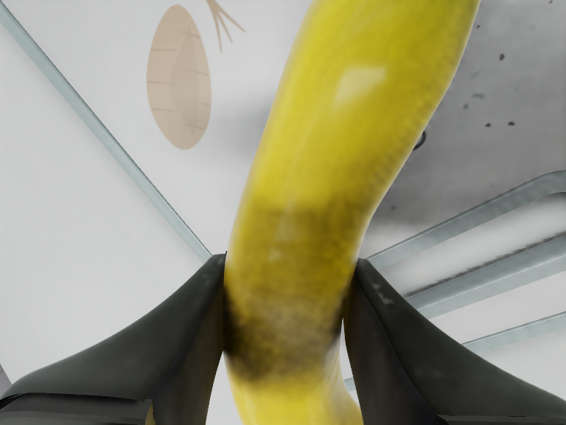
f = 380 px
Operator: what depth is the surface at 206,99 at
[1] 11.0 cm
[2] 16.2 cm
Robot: 2
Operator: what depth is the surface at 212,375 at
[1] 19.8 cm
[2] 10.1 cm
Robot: 2
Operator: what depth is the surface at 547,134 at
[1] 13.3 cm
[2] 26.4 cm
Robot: 1
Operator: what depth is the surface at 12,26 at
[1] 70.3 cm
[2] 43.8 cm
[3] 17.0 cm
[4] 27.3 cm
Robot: 3
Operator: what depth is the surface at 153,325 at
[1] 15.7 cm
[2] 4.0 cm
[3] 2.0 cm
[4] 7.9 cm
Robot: 4
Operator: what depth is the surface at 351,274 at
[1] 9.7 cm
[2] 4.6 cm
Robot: 1
